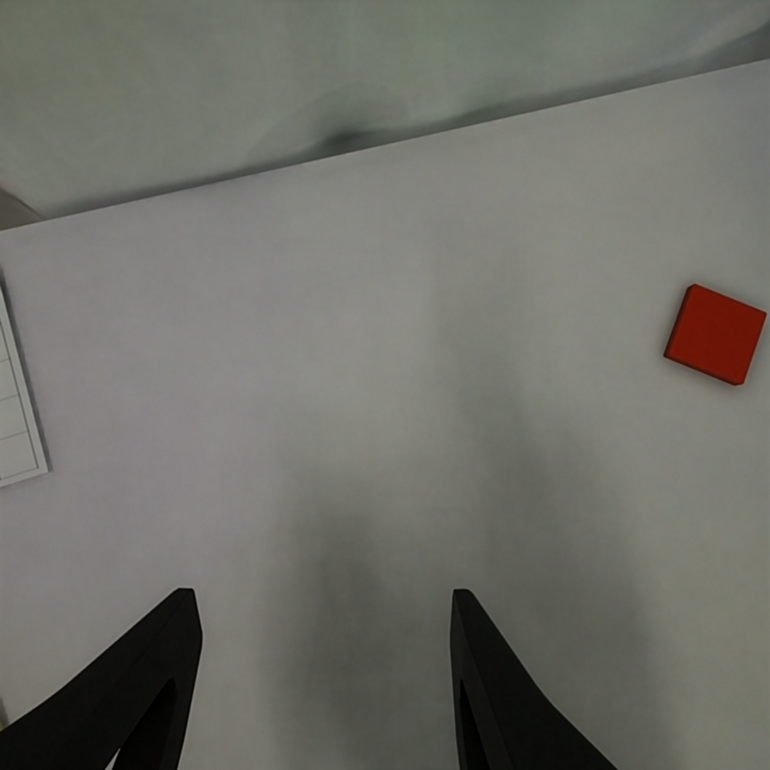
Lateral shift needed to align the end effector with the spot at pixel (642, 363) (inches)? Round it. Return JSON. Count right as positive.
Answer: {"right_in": 4}
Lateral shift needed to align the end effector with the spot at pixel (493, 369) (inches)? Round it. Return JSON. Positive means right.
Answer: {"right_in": 2}
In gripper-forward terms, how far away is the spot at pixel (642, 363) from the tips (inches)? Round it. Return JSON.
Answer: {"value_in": 4}
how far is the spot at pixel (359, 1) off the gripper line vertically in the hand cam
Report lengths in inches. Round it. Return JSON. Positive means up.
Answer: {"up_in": 4}
